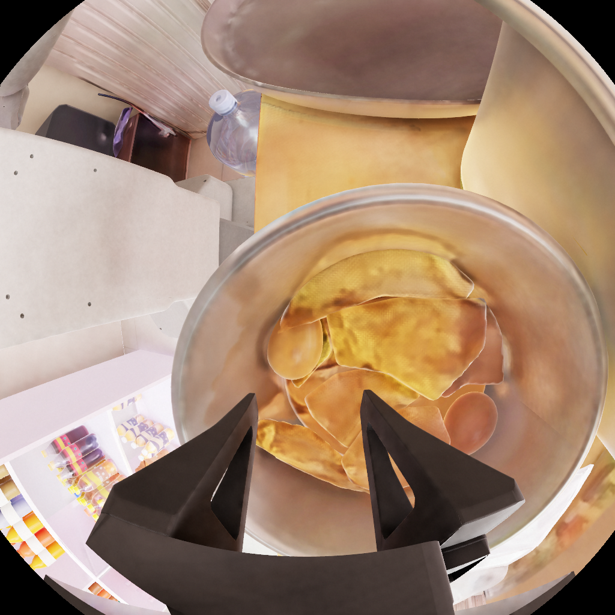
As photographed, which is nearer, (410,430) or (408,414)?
(410,430)

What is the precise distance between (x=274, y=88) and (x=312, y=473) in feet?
0.858

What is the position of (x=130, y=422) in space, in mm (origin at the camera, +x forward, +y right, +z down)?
(1088, -951, 618)

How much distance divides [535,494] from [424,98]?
0.262 meters

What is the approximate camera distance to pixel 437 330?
0.431 feet

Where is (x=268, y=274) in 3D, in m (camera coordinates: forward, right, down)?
(0.105, -0.016, -0.013)

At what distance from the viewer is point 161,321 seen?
0.698 m

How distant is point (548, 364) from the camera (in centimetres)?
9.1

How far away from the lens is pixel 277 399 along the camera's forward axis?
183mm

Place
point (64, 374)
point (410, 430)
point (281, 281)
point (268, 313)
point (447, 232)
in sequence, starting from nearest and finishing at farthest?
point (410, 430)
point (447, 232)
point (281, 281)
point (268, 313)
point (64, 374)

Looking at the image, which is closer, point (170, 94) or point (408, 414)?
point (408, 414)

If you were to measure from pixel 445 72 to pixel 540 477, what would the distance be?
0.915 feet

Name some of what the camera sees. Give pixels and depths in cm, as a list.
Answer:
- yellow tofu slice (424, 337): 13.3 cm
- egg (302, 351): 15.7 cm

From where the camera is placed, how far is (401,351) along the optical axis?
13.8 cm

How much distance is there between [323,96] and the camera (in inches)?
5.05

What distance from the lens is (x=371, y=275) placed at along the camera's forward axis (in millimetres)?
137

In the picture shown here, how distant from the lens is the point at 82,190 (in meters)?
0.168

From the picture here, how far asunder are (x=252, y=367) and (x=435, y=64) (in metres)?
0.270
